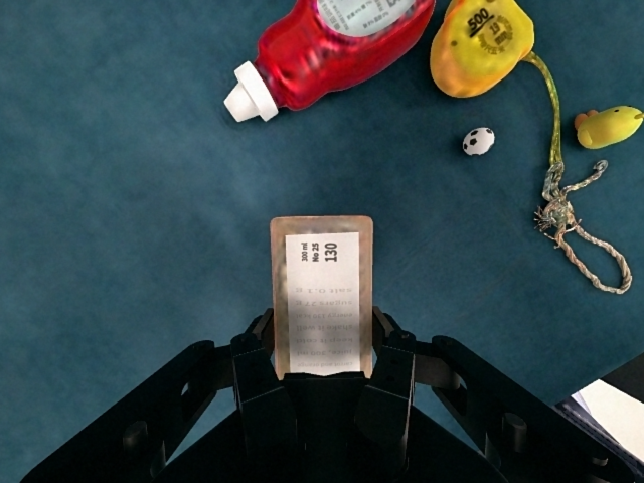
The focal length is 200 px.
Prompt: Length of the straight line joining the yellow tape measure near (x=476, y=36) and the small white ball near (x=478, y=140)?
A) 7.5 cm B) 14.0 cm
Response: A

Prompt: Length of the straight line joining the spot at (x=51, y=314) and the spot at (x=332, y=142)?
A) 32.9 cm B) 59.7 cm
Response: A

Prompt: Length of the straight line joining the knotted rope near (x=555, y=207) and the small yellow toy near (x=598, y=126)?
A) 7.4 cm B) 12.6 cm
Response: A

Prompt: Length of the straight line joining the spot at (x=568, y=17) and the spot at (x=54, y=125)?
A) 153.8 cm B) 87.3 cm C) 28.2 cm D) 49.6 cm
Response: D

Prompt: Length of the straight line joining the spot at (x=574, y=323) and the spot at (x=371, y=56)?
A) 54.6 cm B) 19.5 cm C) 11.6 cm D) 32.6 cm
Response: D

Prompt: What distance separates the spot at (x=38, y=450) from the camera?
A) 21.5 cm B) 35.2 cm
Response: A

